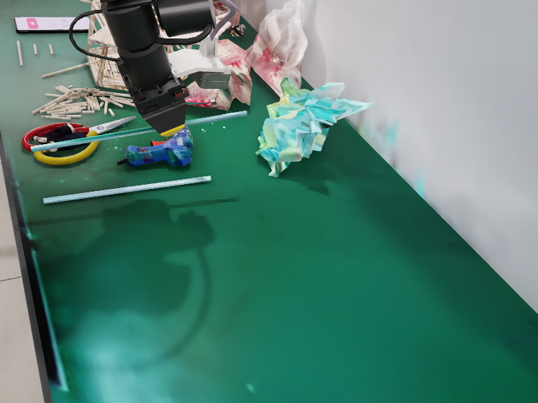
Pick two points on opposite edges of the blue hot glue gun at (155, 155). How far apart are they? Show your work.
True size ≈ 10.9 cm
Endpoints: (129, 165), (192, 143)
Size in the image = √((192 − 129)² + (165 − 143)²) = 67 px
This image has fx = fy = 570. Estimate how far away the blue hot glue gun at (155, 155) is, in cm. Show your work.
Distance from the camera = focal length × true size / size in the image = 570 × 10.9 / 67 = 92.7 cm
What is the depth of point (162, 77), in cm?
71.3
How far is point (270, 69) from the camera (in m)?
1.167
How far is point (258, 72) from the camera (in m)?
1.178
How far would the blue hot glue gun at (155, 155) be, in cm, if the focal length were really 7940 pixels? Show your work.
Distance from the camera = focal length × true size / size in the image = 7940 × 10.9 / 67 = 1291.7 cm
